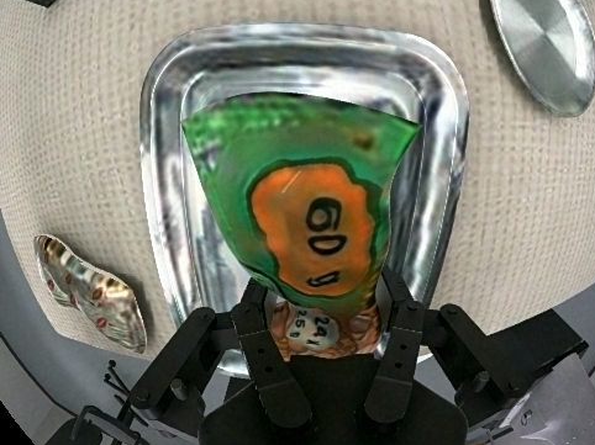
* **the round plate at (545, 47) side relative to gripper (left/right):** right
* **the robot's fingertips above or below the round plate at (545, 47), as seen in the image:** below
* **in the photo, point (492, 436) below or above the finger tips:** below
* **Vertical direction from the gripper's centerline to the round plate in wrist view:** up
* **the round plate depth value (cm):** 12.7
